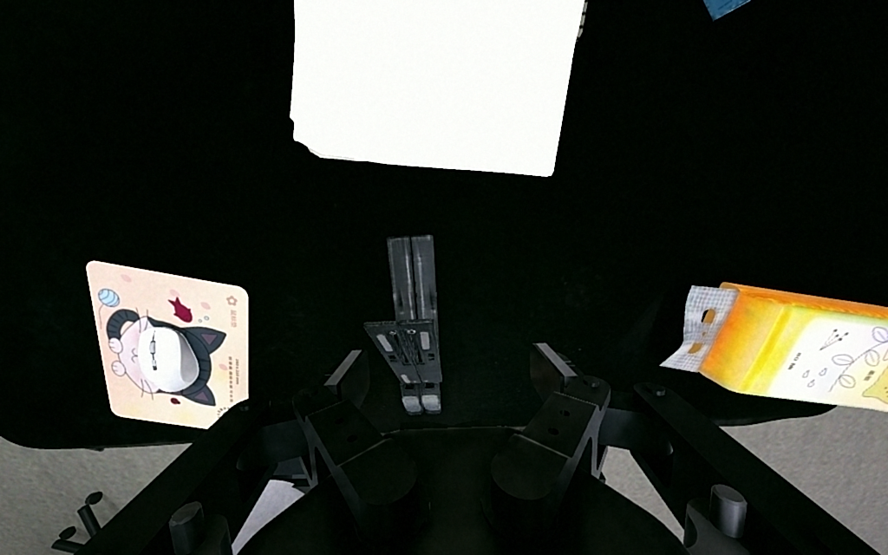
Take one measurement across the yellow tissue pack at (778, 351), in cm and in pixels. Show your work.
Actual size ≈ 13.9 cm
Opposite edges: (772, 397), (788, 292)
Apparent size = √((788 − 772)² + (397 − 292)²) = 106 px
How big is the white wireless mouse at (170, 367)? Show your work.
Actual size ≈ 9.9 cm
Opposite edges: (150, 327), (181, 390)
Apparent size = √((181 − 150)² + (390 − 327)²) = 70 px
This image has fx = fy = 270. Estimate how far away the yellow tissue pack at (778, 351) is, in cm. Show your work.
Distance = focal length × actual size / apparent size = 270 × 13.9 / 106 = 35.4 cm
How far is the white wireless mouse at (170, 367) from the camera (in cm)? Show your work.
Distance = focal length × actual size / apparent size = 270 × 9.9 / 70 = 38.2 cm
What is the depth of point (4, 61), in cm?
29.9
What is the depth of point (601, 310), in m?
0.399
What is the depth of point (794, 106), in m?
0.324
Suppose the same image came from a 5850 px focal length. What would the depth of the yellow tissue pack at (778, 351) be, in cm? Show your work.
Distance = focal length × actual size / apparent size = 5850 × 13.9 / 106 = 767.1 cm
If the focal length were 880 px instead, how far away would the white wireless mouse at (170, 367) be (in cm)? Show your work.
Distance = focal length × actual size / apparent size = 880 × 9.9 / 70 = 124.5 cm
